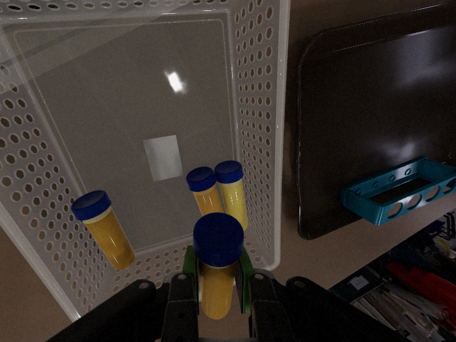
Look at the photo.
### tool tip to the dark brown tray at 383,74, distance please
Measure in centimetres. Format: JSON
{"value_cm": 32}

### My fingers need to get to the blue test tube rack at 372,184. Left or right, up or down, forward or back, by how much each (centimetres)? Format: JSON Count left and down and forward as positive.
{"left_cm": -29, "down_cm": -4, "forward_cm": 18}

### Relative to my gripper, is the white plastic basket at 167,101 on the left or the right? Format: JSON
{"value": "left"}

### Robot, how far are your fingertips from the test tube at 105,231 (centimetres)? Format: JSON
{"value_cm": 12}

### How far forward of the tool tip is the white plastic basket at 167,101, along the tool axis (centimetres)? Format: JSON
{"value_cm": 4}

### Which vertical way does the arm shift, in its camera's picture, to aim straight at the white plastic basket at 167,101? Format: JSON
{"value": "up"}

